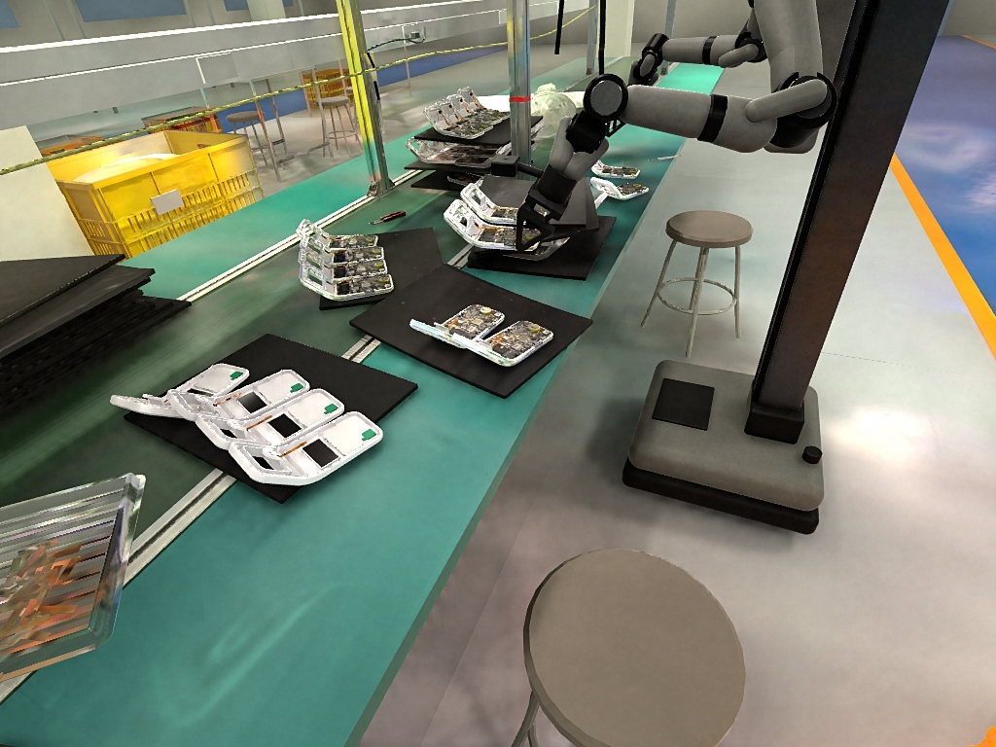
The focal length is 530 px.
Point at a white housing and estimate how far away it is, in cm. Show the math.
Position in the image: (493, 239)
Endpoints: (444, 212), (515, 245)
Size in the image = sqrt((515 - 444)^2 + (245 - 212)^2) = 78 px
True size: about 13.6 cm
Distance = focal length * true size / size in the image = 530 * 13.6 / 78 = 92.4 cm
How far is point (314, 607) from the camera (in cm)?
51.9
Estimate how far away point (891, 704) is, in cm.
106.2
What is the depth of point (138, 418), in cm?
75.5
